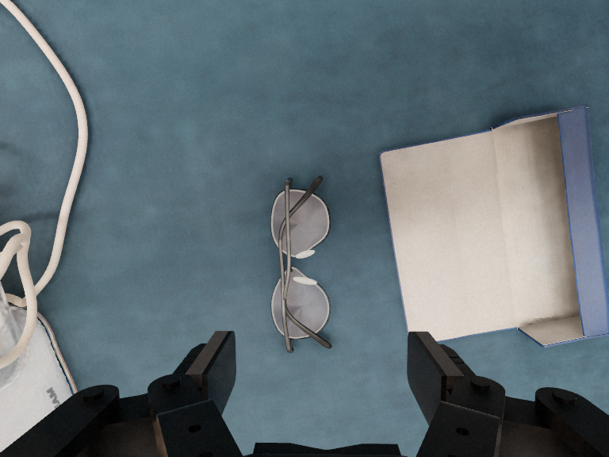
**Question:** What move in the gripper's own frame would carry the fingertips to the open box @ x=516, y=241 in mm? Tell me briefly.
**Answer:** Should be 153 mm right, 24 mm up and 147 mm forward.

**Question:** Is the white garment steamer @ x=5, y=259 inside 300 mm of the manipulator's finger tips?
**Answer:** yes

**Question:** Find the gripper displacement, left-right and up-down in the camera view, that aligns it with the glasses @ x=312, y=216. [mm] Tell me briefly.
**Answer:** Roughly 5 mm left and 43 mm up.

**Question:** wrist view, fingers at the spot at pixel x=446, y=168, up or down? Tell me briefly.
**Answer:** Head up to aim at the spot at pixel x=446, y=168.

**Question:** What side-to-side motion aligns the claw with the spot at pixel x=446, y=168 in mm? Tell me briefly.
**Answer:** 97 mm right, approximately.

